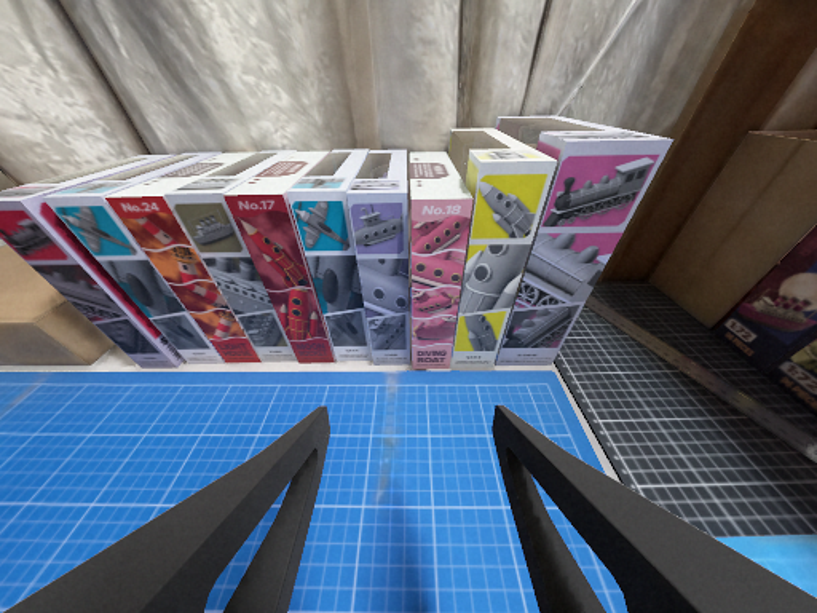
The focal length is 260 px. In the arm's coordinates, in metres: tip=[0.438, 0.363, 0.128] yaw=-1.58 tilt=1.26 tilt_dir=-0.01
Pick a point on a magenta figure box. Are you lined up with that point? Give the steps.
Magenta figure box: at (568, 225)
Spot straight below the gripper: (412, 506)
Gap right in the image ≈ 0.112 m
Gap up in the image ≈ 0.123 m
Image right, in the arm's axes = (cos(yaw), sin(yaw)) = (cos(-1.58), sin(-1.58)) = (-0.009, -1.000)
Image up, in the arm's axes = (-sin(yaw), cos(yaw)) = (1.000, -0.009)
Move = gap right × image right + gap up × image up = 0.112 × (-0.009, -1.000) + 0.123 × (1.000, -0.009) = (0.122, -0.113) m
New position = tip + move = (0.438, 0.363) + (0.122, -0.113) = (0.560, 0.250) m
Distance to move = √(0.122² + (-0.113)²) = 0.166 m
Lined up (within 0.02 m)? 0.166 ≥ 0.02, so no
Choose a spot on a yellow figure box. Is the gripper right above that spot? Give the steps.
Yellow figure box: at (495, 222)
Spot straight below the gripper: (412, 506)
Gap right in the image ≈ 0.060 m
Gap up in the image ≈ 0.121 m
Image right, in the arm's axes = (cos(yaw), sin(yaw)) = (cos(-1.58), sin(-1.58)) = (-0.009, -1.000)
Image up, in the arm's axes = (-sin(yaw), cos(yaw)) = (1.000, -0.009)
Move = gap right × image right + gap up × image up = 0.060 × (-0.009, -1.000) + 0.121 × (1.000, -0.009) = (0.120, -0.061) m
New position = tip + move = (0.438, 0.363) + (0.120, -0.061) = (0.558, 0.302) m
Distance to move = √(0.120² + (-0.061)²) = 0.135 m
Lined up (within 0.02 m)? 0.135 ≥ 0.02, so no
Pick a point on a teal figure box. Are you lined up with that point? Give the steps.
Teal figure box: at (331, 261)
Spot straight below the gripper: (412, 506)
Gap right in the image ≈ -0.062 m
Gap up in the image ≈ 0.132 m
Image right, in the arm's axes = (cos(yaw), sin(yaw)) = (cos(-1.58), sin(-1.58)) = (-0.009, -1.000)
Image up, in the arm's axes = (-sin(yaw), cos(yaw)) = (1.000, -0.009)
Move = gap right × image right + gap up × image up = -0.062 × (-0.009, -1.000) + 0.132 × (1.000, -0.009) = (0.133, 0.061) m
New position = tip + move = (0.438, 0.363) + (0.133, 0.061) = (0.571, 0.424) m
Distance to move = √(0.133² + 0.061²) = 0.146 m
Lined up (within 0.02 m)? 0.146 ≥ 0.02, so no
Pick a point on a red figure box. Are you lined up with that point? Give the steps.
Red figure box: at (280, 253)
Spot straight below the gripper: (412, 506)
Gap right in the image ≈ -0.099 m
Gap up in the image ≈ 0.130 m
Image right, in the arm's axes = (cos(yaw), sin(yaw)) = (cos(-1.58), sin(-1.58)) = (-0.009, -1.000)
Image up, in the arm's axes = (-sin(yaw), cos(yaw)) = (1.000, -0.009)
Move = gap right × image right + gap up × image up = -0.099 × (-0.009, -1.000) + 0.130 × (1.000, -0.009) = (0.131, 0.098) m
New position = tip + move = (0.438, 0.363) + (0.131, 0.098) = (0.569, 0.461) m
Distance to move = √(0.131² + 0.098²) = 0.164 m
Lined up (within 0.02 m)? 0.164 ≥ 0.02, so no
